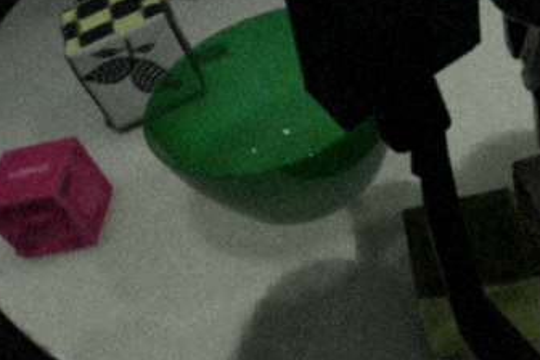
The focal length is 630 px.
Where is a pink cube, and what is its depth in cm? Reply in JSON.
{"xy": [58, 203], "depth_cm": 39.3}
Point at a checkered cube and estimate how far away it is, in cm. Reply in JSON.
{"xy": [106, 44], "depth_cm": 45.9}
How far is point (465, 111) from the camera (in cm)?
43.1
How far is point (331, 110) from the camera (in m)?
0.140
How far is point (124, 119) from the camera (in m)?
0.498
